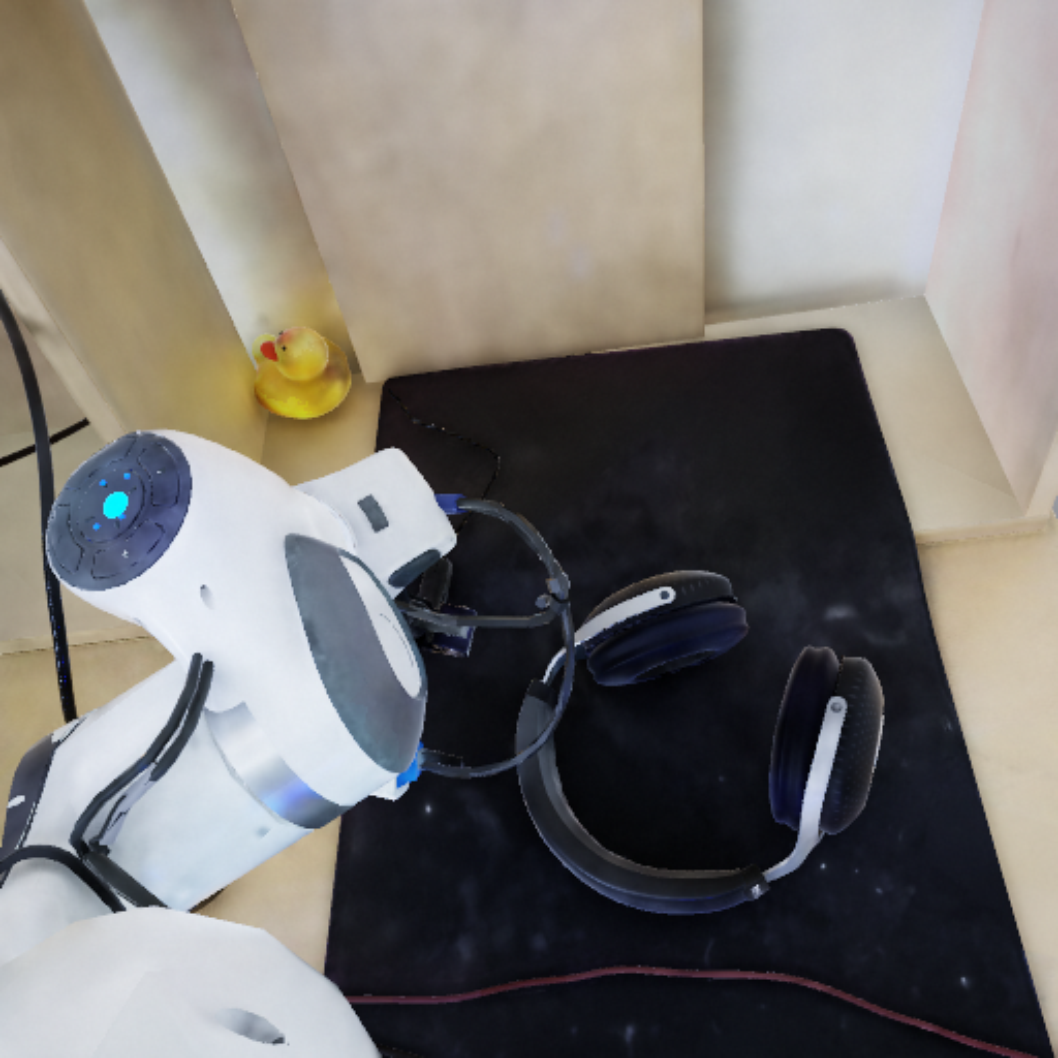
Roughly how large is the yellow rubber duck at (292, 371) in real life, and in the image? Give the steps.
Real size: about 8.1 cm
Edges: (256, 371), (350, 371)
Size in pixels = 350 - 256 = 94 px
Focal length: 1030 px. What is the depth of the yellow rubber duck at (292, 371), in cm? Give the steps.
Depth = focal length * real size / size in pixels = 1030 * 8.1 / 94 = 88.8 cm
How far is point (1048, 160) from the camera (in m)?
0.628
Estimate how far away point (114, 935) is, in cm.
23.1
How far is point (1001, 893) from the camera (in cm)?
59.2
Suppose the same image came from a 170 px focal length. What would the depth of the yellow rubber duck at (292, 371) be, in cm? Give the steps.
Depth = focal length * real size / size in pixels = 170 * 8.1 / 94 = 14.6 cm
